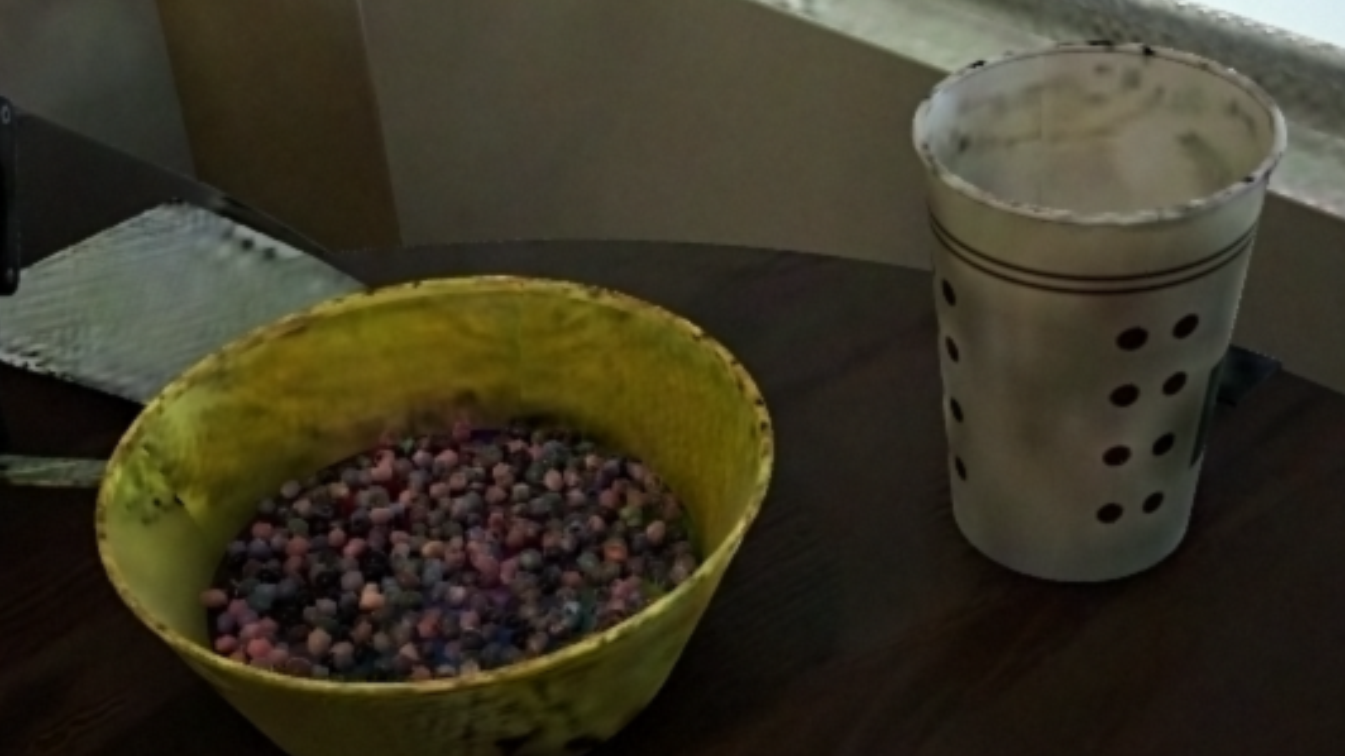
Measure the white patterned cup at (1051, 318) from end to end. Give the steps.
Real size ≈ 14.2 cm
Endpoints: (989, 558), (1123, 42)
Size in pixels = √((1123 - 989)² + (558 - 42)²) = 533 px
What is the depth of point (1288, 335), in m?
1.153
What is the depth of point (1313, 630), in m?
0.558
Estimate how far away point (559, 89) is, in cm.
160.1
